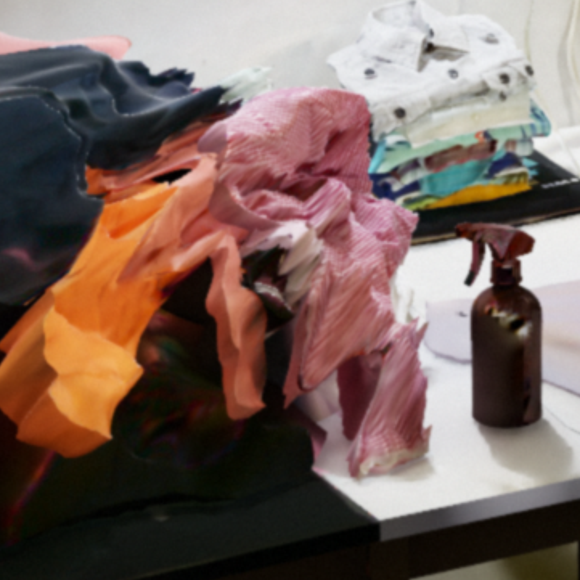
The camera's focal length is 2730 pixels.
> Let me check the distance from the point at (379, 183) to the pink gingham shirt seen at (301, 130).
1.5 ft
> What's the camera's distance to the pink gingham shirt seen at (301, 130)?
9.2 ft
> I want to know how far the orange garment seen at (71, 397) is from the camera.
8.3 ft
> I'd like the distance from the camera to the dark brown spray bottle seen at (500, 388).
8.9 ft
